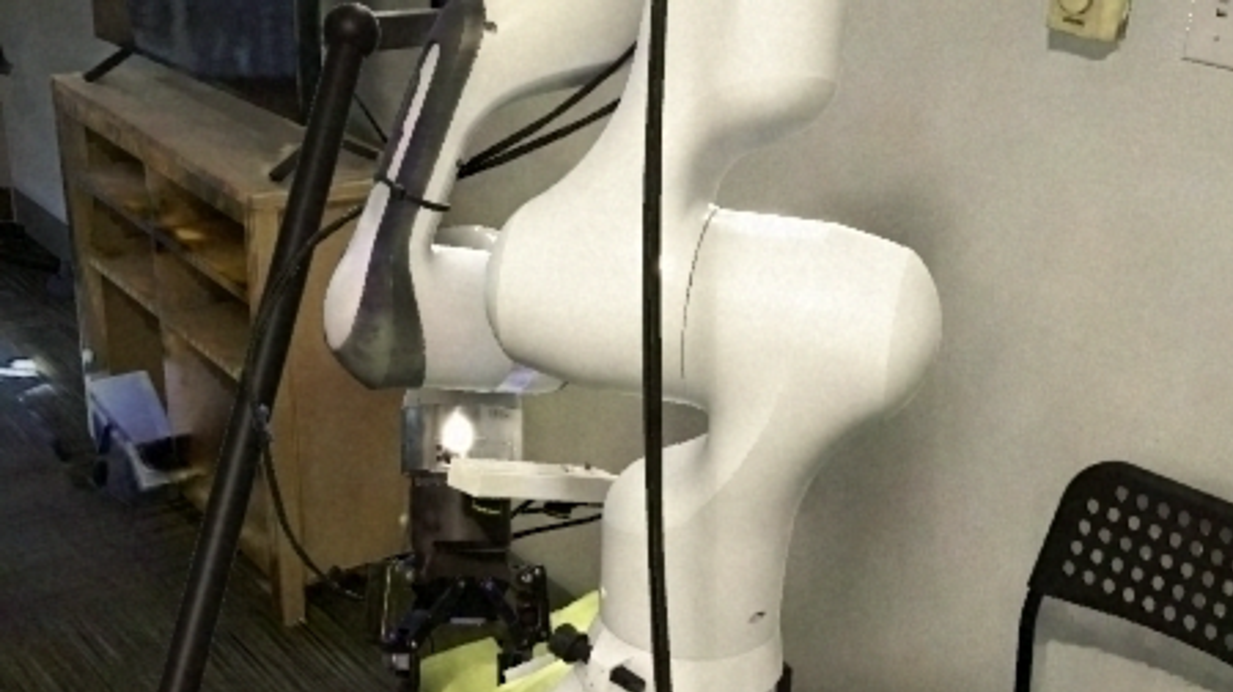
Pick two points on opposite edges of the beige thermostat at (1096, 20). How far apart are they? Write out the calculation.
Physical span ≈ 7.9 cm
Endpoints: (1046, 20), (1128, 20)
Span in the image = 1128 − 1046 = 82 px
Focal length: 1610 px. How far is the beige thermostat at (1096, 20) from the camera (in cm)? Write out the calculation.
Depth = focal length × physical span / span in the image = 1610 × 7.9 / 82 = 155.1 cm
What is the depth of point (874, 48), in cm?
184.1
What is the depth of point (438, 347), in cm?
104.7
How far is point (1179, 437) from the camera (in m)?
1.644
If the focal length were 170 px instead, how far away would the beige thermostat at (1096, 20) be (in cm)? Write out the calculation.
Depth = focal length × physical span / span in the image = 170 × 7.9 / 82 = 16.4 cm
